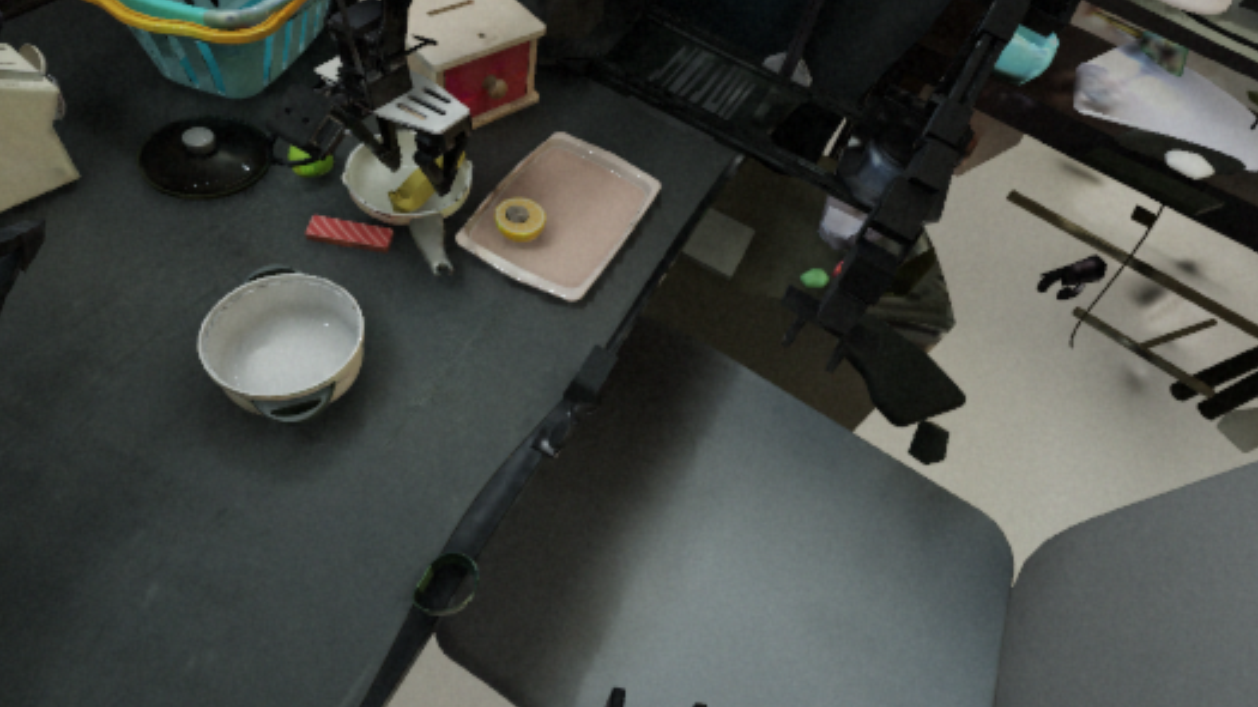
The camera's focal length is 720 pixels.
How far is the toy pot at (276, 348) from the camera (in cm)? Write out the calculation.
True size ≈ 12.2 cm
Edges: (234, 290), (339, 395)
Size in the image = √((339 − 234)² + (395 − 290)²) = 148 px
Distance from the camera = focal length × true size ÷ size in the image = 720 × 12.2 ÷ 148 = 59.4 cm
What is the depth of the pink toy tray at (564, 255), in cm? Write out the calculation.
True size ≈ 15.2 cm
Edges: (505, 177), (616, 251)
Size in the image = √((616 − 505)² + (251 − 177)²) = 133 px
Distance from the camera = focal length × true size ÷ size in the image = 720 × 15.2 ÷ 133 = 82.3 cm
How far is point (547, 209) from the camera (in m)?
0.802
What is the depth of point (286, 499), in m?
0.559
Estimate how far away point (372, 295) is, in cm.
68.4
